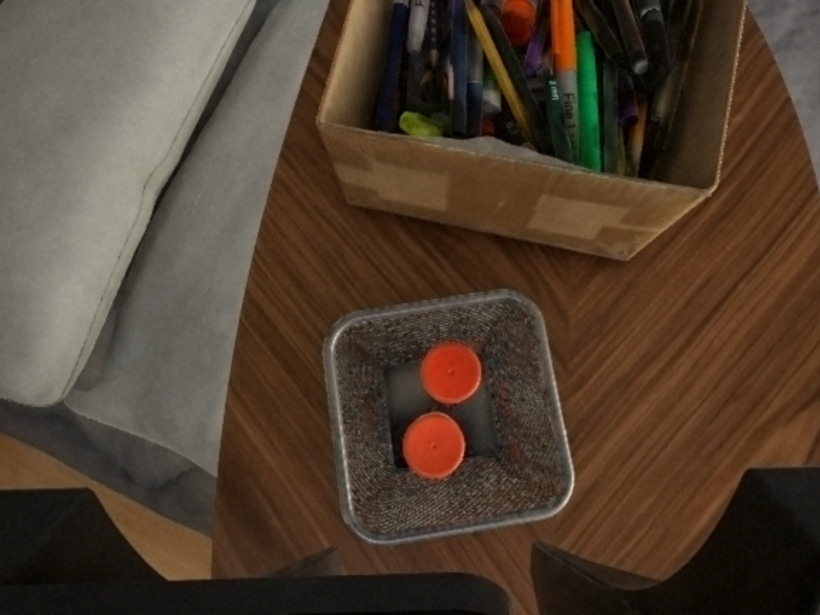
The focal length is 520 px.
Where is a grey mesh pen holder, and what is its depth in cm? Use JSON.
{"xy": [484, 442], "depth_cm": 32.6}
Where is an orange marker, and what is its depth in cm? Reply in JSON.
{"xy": [563, 49], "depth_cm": 31.7}
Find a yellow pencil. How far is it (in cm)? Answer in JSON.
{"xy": [516, 107], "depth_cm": 32.0}
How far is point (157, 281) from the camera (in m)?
0.670
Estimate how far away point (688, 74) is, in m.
0.317
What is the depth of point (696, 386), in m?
0.334
